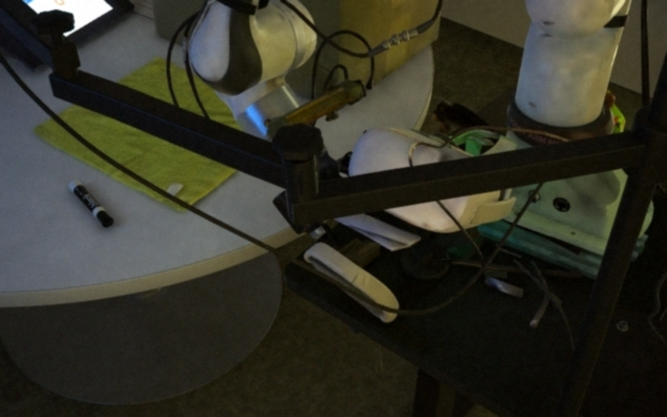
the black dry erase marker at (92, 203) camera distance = 4 feet
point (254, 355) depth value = 6 feet
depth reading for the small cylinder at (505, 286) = 3 feet
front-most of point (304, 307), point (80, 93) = point (80, 93)
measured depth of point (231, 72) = 3 feet
